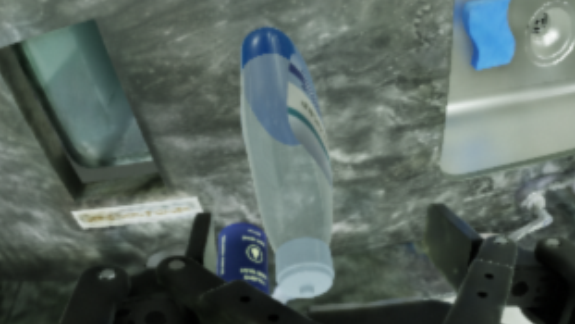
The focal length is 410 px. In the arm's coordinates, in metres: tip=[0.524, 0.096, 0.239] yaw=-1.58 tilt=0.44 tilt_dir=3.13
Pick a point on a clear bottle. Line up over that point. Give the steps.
Clear bottle: at (304, 260)
Going straight down, the gripper lands at: (279, 6)
Offset right in the image ≈ -0.001 m
Offset up in the image ≈ -0.049 m
Image right, in the arm's axes = (cos(yaw), sin(yaw)) = (cos(-1.58), sin(-1.58)) = (-0.009, -1.000)
Image up, in the arm's axes = (-sin(yaw), cos(yaw)) = (1.000, -0.009)
Move = offset right * image right + offset up * image up = -0.001 * (-0.009, -1.000) + (-0.049) * (1.000, -0.009) = (-0.049, 0.001) m
Target = tip + move = (0.524, 0.096) + (-0.049, 0.001) = (0.475, 0.097) m
Distance to move = sqrt((-0.049)^2 + 0.001^2) = 0.049 m
Lined up to begin with (within 0.02 m)? 0.049 >= 0.02, so no
